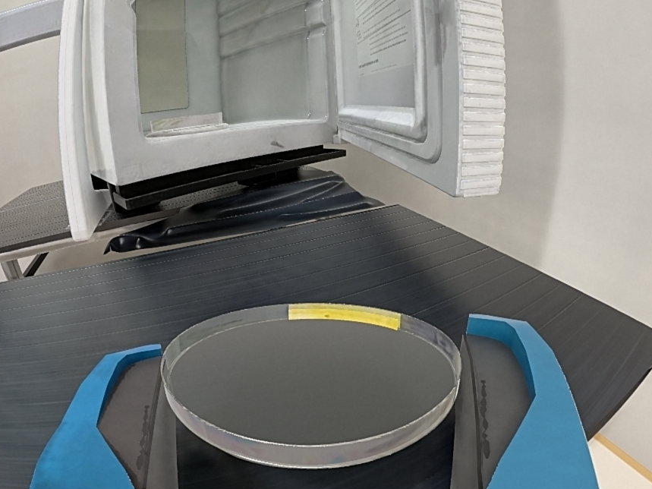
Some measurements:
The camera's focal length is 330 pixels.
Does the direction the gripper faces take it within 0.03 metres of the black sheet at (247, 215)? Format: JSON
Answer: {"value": false}
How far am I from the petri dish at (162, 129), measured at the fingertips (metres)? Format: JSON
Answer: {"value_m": 0.320}
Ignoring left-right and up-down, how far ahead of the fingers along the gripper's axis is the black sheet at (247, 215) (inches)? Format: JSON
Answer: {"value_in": 8.0}
